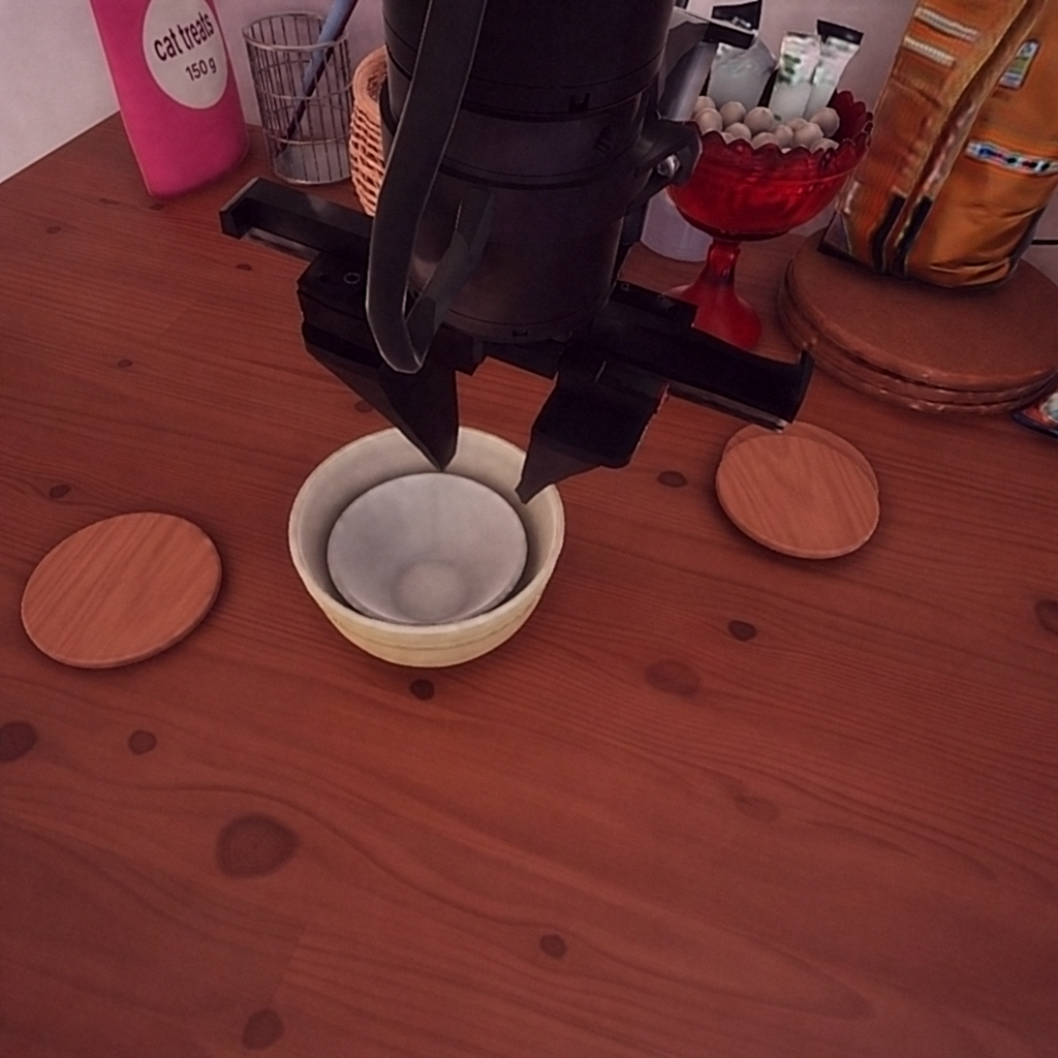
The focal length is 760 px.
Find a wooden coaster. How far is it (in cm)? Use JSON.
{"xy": [162, 571], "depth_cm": 36.5}
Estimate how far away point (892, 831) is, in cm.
31.1
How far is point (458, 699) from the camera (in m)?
0.338
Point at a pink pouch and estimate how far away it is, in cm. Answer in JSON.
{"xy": [201, 145], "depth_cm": 59.3}
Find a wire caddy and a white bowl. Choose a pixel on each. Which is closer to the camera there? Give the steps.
Wire caddy: pixel (311, 172), depth ≈ 63.0 cm
White bowl: pixel (476, 541), depth ≈ 36.8 cm
Compare the depths: 36.8 < 63.0
Closer to the camera: white bowl
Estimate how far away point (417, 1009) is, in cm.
26.2
